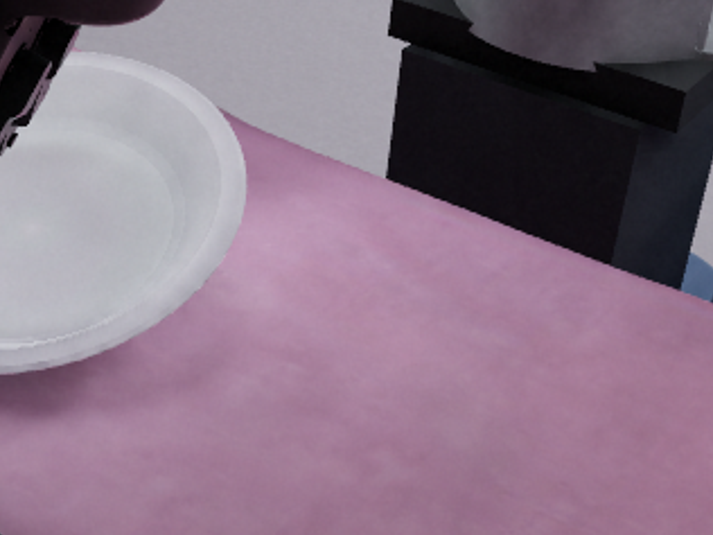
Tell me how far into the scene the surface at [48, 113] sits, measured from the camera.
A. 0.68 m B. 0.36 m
A
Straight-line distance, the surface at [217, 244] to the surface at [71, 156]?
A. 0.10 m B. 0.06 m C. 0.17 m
A
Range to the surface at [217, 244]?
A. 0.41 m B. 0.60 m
B
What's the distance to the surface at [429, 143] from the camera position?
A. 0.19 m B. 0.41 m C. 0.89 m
C
